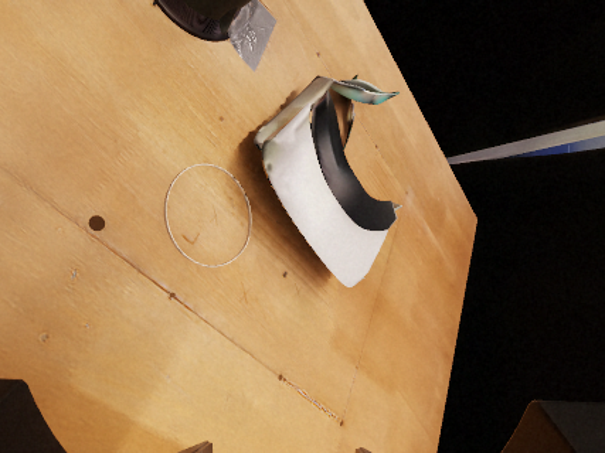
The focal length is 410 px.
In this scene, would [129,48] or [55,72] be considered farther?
[129,48]

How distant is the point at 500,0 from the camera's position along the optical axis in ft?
2.335

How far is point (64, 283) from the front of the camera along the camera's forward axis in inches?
9.19

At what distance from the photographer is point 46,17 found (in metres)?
0.241

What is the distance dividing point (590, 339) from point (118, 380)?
2.079 feet

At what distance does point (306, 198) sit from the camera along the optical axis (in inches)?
12.44

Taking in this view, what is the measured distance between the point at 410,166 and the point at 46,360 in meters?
0.488

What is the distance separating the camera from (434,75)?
0.876m

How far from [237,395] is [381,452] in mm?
226

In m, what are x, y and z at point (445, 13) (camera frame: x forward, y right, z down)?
(0.756, 0.260, -0.387)

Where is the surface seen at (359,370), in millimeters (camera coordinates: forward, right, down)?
(438, 60, 152)

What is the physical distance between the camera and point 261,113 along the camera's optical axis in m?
0.369

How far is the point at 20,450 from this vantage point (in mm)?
47

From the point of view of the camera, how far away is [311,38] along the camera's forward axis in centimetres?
43.8

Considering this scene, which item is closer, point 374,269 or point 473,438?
point 374,269

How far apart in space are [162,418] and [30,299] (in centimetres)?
11.3

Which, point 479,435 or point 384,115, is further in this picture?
point 479,435
